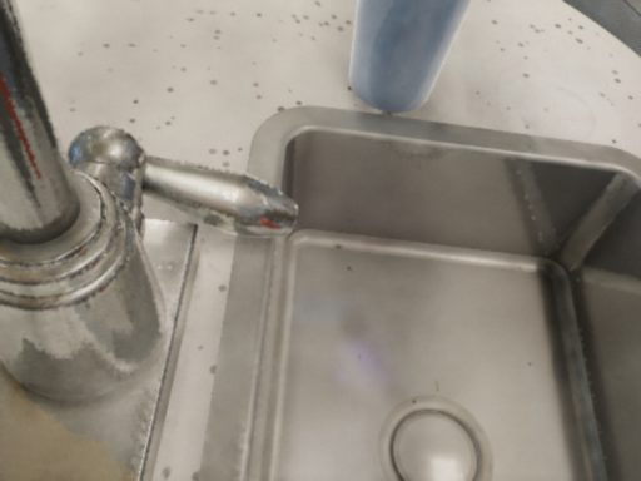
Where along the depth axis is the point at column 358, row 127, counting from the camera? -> 271 mm
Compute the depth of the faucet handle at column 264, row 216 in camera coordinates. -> 204 mm
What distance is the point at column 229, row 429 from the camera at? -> 192 mm
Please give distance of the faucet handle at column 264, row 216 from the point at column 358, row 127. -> 87 mm
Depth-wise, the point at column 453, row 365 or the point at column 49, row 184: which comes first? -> the point at column 49, row 184
